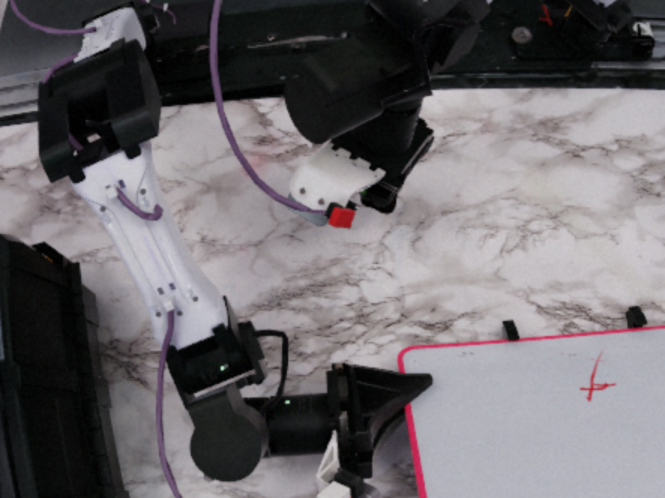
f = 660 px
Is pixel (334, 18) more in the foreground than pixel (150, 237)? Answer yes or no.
No
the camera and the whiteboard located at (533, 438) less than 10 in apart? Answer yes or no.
No
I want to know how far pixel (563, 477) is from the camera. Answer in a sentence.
It's 19.5 in away.
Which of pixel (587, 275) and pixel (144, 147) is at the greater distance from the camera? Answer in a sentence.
That's pixel (587, 275).
